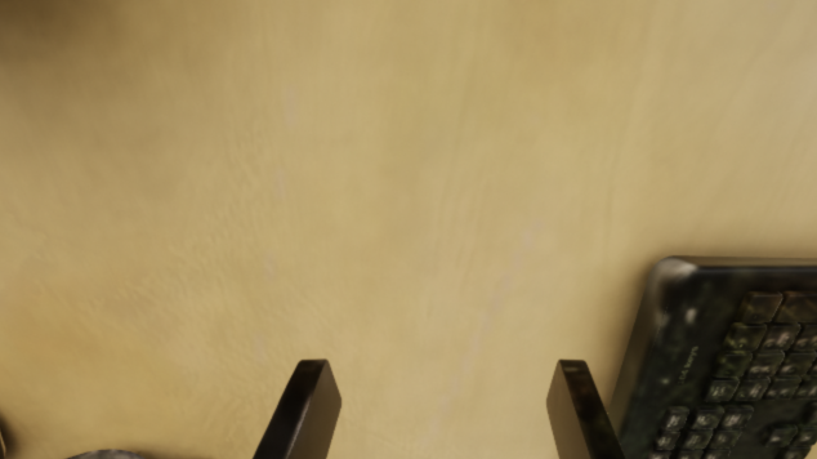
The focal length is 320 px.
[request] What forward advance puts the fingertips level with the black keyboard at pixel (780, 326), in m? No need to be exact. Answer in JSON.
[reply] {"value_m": 0.06}
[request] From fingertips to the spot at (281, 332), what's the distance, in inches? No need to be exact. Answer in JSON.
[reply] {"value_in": 7}
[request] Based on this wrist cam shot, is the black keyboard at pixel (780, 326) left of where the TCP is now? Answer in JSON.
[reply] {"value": false}
